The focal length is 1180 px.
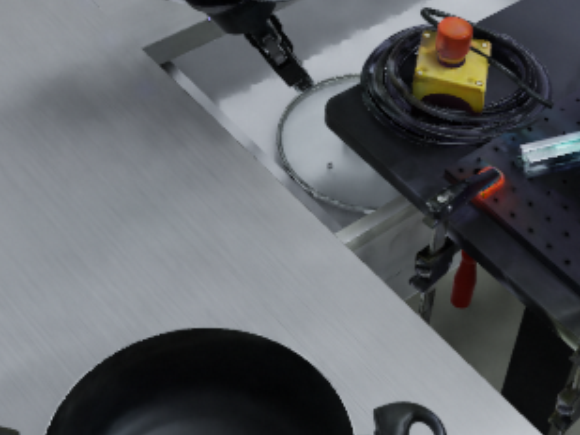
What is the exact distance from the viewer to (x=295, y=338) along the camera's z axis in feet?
3.696

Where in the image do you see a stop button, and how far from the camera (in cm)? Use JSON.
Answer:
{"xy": [443, 51], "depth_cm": 121.1}

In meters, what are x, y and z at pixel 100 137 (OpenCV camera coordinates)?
(-0.196, -0.083, 1.289)

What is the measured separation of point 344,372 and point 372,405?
0.044 m

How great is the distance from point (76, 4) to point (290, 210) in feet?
1.288

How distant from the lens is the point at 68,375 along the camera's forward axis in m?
1.098

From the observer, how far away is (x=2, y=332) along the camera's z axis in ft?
3.699

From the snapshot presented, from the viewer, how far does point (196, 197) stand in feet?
4.062

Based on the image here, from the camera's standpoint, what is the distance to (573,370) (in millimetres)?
1270

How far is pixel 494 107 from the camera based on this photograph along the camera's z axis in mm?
1242

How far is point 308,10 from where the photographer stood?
1728 millimetres

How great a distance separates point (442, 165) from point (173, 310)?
0.311 m

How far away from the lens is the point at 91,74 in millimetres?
1351

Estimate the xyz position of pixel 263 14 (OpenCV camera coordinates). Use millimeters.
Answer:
(-25, -206, 1223)

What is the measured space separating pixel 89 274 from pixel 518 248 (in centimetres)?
41.6
